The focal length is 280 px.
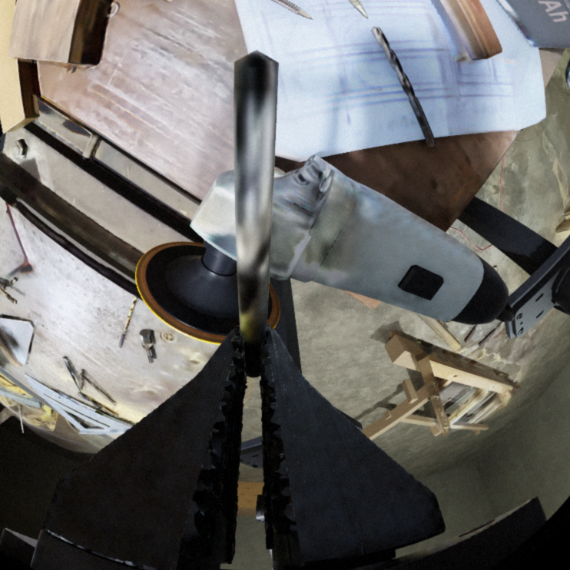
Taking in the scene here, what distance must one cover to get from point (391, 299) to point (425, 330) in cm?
158.5

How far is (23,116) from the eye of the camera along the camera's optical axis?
112 mm

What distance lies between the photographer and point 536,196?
109.9 cm

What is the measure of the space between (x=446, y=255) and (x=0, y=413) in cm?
174.7

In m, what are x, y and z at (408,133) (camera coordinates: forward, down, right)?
(0.161, -0.101, 0.087)

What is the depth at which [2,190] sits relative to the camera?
0.178 metres

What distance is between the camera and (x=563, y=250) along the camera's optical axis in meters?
0.232

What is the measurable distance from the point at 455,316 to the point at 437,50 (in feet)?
0.626

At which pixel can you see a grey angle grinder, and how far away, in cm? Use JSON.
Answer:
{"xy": [350, 254], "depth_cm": 13.7}

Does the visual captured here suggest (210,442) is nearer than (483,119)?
Yes

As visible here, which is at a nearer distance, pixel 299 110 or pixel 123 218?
pixel 299 110

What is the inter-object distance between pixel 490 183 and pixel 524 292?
117.0cm

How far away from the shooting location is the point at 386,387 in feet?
5.946

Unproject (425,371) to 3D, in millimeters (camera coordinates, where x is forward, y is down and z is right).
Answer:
(1304, 466, 722)

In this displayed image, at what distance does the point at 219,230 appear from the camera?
13.2 cm

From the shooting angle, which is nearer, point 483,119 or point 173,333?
point 483,119

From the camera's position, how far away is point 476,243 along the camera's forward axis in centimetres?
122.9

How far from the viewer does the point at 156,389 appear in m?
0.331
